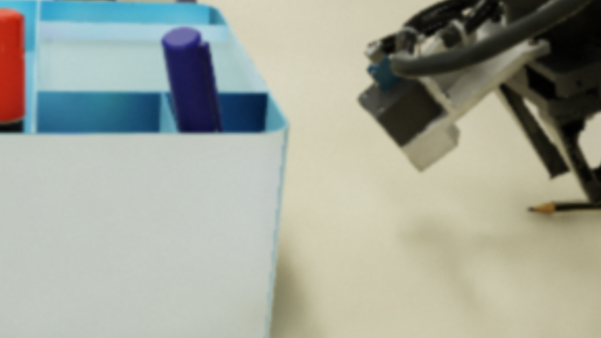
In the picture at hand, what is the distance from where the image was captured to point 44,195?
36.2 cm

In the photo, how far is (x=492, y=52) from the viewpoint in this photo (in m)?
0.406

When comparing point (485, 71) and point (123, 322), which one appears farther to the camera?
point (485, 71)

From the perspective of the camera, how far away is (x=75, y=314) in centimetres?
38.5

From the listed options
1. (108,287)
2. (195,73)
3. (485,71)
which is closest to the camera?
(195,73)

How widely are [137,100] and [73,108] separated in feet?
0.086

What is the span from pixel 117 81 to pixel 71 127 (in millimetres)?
43

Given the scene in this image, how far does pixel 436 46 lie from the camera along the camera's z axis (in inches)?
19.92

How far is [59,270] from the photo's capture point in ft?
1.232

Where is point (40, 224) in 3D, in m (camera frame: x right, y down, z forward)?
(-0.097, 0.021, 0.366)

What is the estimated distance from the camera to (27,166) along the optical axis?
35.6 centimetres

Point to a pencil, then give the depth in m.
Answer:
[556, 208], 0.569 m

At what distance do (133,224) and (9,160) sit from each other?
5.3cm

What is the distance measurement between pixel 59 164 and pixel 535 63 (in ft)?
0.832

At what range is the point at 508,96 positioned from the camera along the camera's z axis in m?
0.559

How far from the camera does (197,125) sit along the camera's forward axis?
0.366 metres

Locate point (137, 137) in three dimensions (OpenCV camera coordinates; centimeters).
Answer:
(-6.0, -1.1, 36.1)
